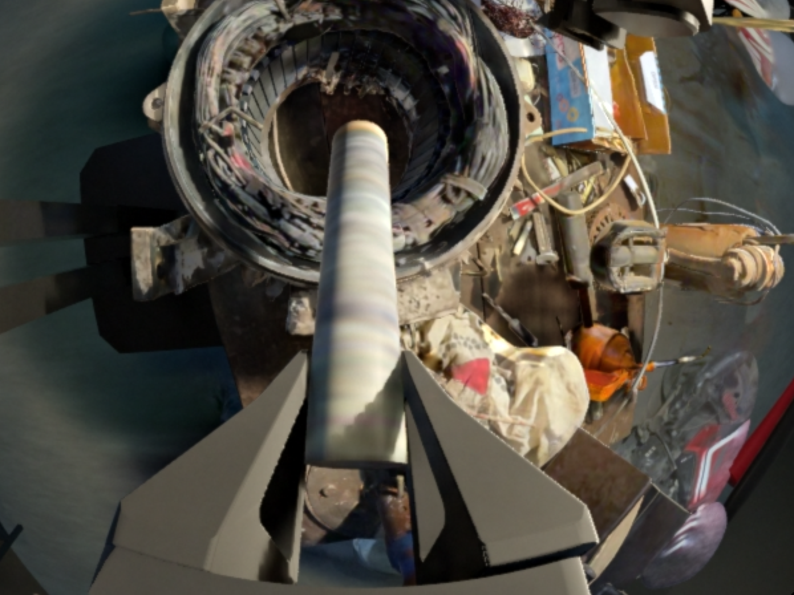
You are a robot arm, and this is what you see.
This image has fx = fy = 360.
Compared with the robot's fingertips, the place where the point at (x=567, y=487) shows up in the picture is lower.
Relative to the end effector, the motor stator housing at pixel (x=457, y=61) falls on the right.
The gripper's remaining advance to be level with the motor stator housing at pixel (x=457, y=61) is 17.7 cm.
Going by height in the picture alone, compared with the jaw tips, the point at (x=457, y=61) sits higher.
